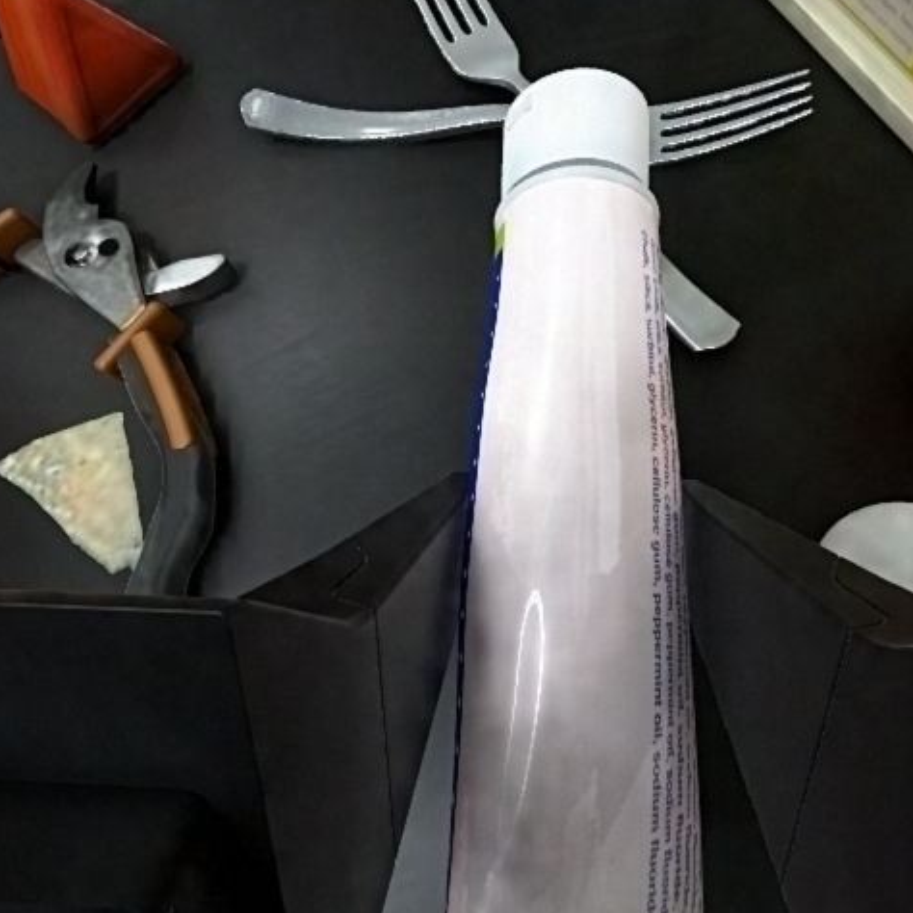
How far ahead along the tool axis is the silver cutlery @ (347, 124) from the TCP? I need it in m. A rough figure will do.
0.13 m.

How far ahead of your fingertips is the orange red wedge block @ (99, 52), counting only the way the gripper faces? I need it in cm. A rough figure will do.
12 cm.

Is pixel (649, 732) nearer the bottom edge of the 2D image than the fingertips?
Yes.

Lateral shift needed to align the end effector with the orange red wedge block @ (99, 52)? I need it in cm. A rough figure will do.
15 cm to the left.

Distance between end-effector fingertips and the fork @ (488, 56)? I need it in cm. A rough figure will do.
17 cm.

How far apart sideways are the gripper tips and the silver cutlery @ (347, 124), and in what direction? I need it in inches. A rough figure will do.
3 in to the left.

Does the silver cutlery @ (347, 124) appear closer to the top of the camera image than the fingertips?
Yes.

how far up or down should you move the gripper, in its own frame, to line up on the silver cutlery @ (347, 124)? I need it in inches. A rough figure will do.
3 in up.

